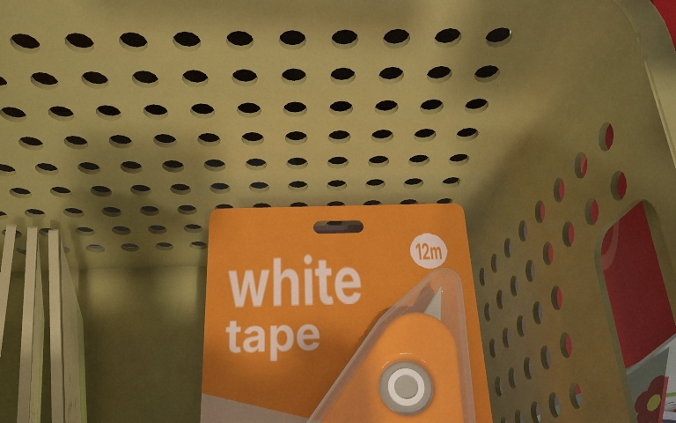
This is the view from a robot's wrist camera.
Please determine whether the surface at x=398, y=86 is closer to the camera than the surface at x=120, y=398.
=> Yes.
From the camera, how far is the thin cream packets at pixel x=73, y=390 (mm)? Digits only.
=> 246
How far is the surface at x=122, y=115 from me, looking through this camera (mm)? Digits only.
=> 229
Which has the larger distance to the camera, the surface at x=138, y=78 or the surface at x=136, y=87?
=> surface at x=138, y=78
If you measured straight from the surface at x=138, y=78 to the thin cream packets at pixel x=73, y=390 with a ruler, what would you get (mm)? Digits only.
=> 125
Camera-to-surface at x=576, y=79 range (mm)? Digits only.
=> 206
